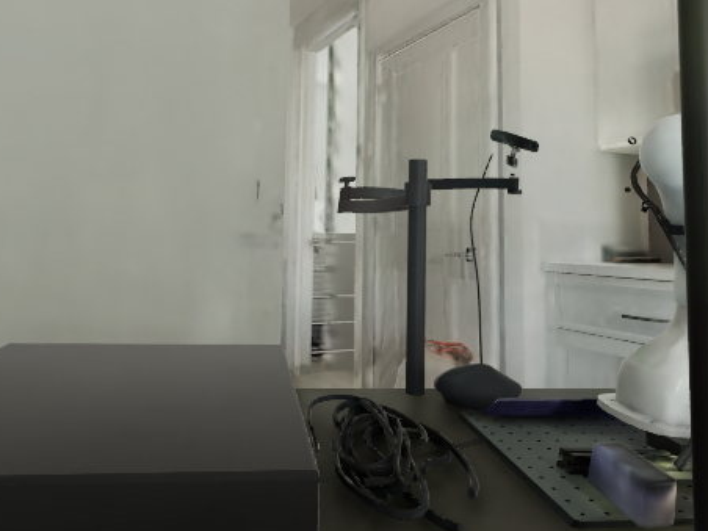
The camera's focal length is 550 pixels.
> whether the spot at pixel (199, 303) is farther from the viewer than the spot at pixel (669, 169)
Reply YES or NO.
YES
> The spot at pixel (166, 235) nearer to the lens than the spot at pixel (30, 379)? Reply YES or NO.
NO
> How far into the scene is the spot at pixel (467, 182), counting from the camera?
1.33 meters
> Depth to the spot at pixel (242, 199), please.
1.65 meters
